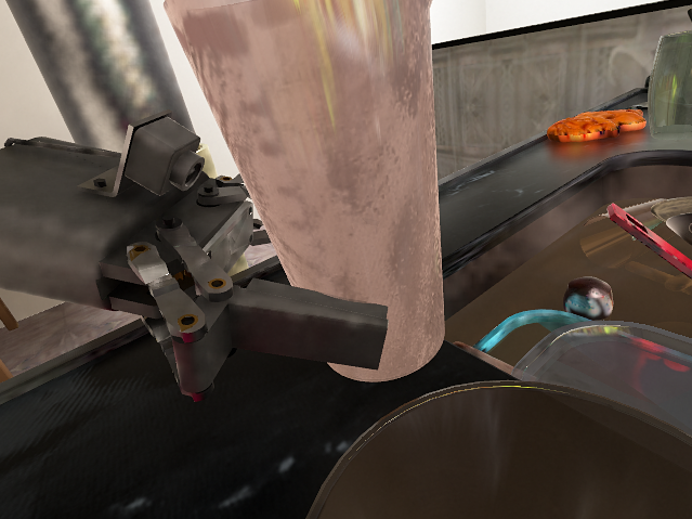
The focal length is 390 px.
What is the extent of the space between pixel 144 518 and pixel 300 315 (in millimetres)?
132

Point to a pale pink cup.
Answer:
(321, 178)

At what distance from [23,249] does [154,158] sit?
5.9 cm

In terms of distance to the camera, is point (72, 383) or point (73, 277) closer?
point (73, 277)

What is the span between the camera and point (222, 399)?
241mm

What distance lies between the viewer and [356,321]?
138 mm

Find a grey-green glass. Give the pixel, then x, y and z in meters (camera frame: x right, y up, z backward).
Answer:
(675, 88), at (0.401, 0.208, -0.473)

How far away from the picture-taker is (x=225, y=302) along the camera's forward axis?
13.8cm

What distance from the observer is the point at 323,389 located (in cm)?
23.3

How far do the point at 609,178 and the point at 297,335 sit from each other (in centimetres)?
52.6

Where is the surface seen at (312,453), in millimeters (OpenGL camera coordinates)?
(-17, -96, -196)

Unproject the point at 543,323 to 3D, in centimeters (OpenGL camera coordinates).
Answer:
(17.0, -5.5, -33.8)

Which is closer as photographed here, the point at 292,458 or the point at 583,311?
the point at 292,458

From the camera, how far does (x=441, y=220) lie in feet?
1.364

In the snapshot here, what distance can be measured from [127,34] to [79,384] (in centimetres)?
35.6

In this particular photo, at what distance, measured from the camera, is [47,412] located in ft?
0.853

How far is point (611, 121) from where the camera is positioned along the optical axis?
0.563m

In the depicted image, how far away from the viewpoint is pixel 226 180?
0.691 ft

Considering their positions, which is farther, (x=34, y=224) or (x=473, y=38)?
(x=473, y=38)
